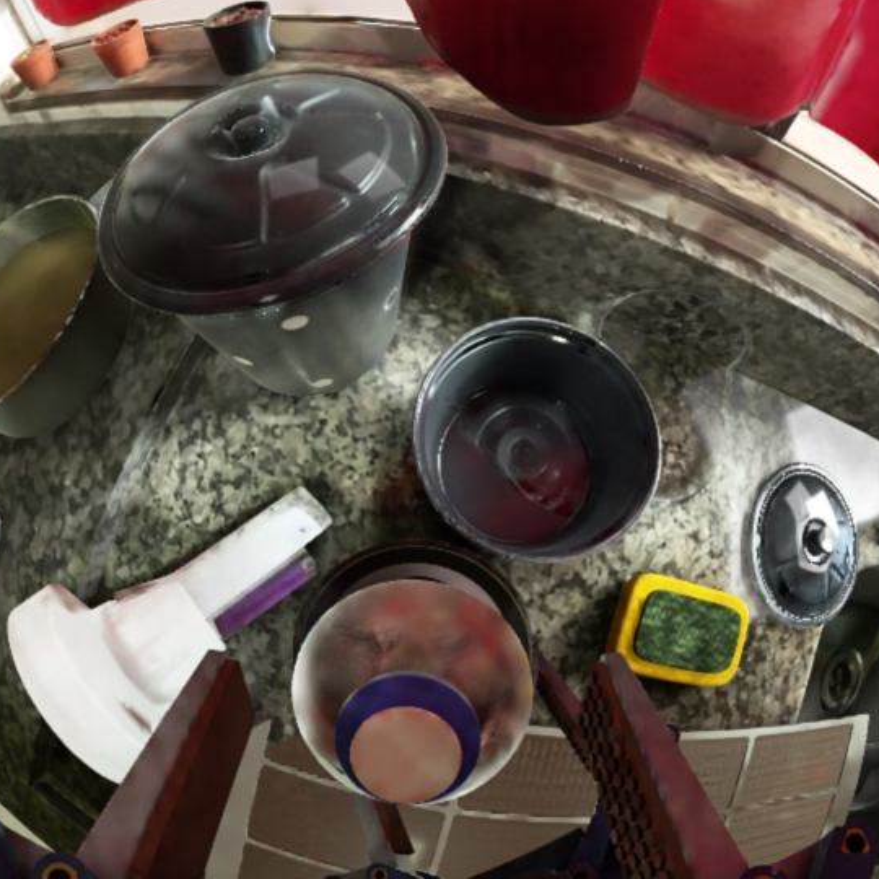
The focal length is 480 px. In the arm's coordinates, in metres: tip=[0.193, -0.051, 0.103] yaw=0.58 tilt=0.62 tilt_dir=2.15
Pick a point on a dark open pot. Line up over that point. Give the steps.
Dark open pot: at (531, 415)
Going straight down, the gripper lands at: (419, 615)
Gap right in the image ≈ 0.077 m
Gap up in the image ≈ 0.132 m
Image right, in the arm's axes = (cos(yaw), sin(yaw)) = (cos(0.58), sin(0.58)) = (0.836, 0.548)
Image up, in the arm's axes = (-sin(yaw), cos(yaw)) = (-0.548, 0.836)
Move = gap right × image right + gap up × image up = 0.077 × (0.836, 0.548) + 0.132 × (-0.548, 0.836) = (-0.008, 0.153) m
Goal = tip + move = (0.193, -0.051) + (-0.008, 0.153) = (0.185, 0.102) m
Length of the move = √((-0.008)² + 0.153²) = 0.153 m
Lined up already (within 0.02 m)? 0.153 ≥ 0.02, so no
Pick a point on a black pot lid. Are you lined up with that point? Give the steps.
Black pot lid: at (811, 562)
Going straight down, the gripper lands at: (419, 615)
Gap right in the image ≈ 0.297 m
Gap up in the image ≈ 0.008 m
Image right, in the arm's axes = (cos(yaw), sin(yaw)) = (cos(0.58), sin(0.58)) = (0.836, 0.548)
Image up, in the arm's axes = (-sin(yaw), cos(yaw)) = (-0.548, 0.836)
Move = gap right × image right + gap up × image up = 0.297 × (0.836, 0.548) + 0.008 × (-0.548, 0.836) = (0.244, 0.169) m
Goal = tip + move = (0.193, -0.051) + (0.244, 0.169) = (0.437, 0.118) m
Length of the move = √(0.244² + 0.169²) = 0.297 m
Lined up (within 0.02 m)? 0.297 ≥ 0.02, so no
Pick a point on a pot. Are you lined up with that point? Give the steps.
Pot: at (30, 363)
Going straight down, the gripper lands at: (419, 615)
Gap right in the image ≈ -0.292 m
Gap up in the image ≈ 0.149 m
Image right, in the arm's axes = (cos(yaw), sin(yaw)) = (cos(0.58), sin(0.58)) = (0.836, 0.548)
Image up, in the arm's axes = (-sin(yaw), cos(yaw)) = (-0.548, 0.836)
Move = gap right × image right + gap up × image up = -0.292 × (0.836, 0.548) + 0.149 × (-0.548, 0.836) = (-0.326, -0.035) m
Goal = tip + move = (0.193, -0.051) + (-0.326, -0.035) = (-0.133, -0.086) m
Length of the move = √((-0.326)² + (-0.035)²) = 0.328 m
Lined up (within 0.02 m)? 0.328 ≥ 0.02, so no
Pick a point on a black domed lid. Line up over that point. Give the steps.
Black domed lid: at (246, 228)
Going straight down, the gripper lands at: (419, 615)
Gap right in the image ≈ -0.071 m
Gap up in the image ≈ 0.151 m
Image right, in the arm's axes = (cos(yaw), sin(yaw)) = (cos(0.58), sin(0.58)) = (0.836, 0.548)
Image up, in the arm's axes = (-sin(yaw), cos(yaw)) = (-0.548, 0.836)
Move = gap right × image right + gap up × image up = -0.071 × (0.836, 0.548) + 0.151 × (-0.548, 0.836) = (-0.142, 0.087) m
Goal = tip + move = (0.193, -0.051) + (-0.142, 0.087) = (0.051, 0.036) m
Length of the move = √((-0.142)² + 0.087²) = 0.167 m
Lined up already (within 0.02 m)? 0.167 ≥ 0.02, so no
